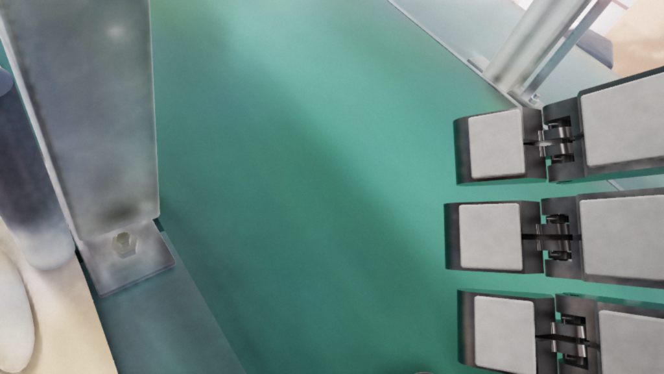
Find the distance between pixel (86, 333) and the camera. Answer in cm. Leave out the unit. 15.4
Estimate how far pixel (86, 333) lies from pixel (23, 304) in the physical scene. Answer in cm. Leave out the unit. 2.6
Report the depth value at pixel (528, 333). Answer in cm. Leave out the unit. 13.7
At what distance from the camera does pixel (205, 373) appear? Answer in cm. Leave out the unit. 16.2
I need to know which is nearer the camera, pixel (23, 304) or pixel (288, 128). pixel (23, 304)
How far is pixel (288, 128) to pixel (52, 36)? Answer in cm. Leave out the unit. 18.1
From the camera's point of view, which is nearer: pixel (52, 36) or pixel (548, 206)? pixel (52, 36)
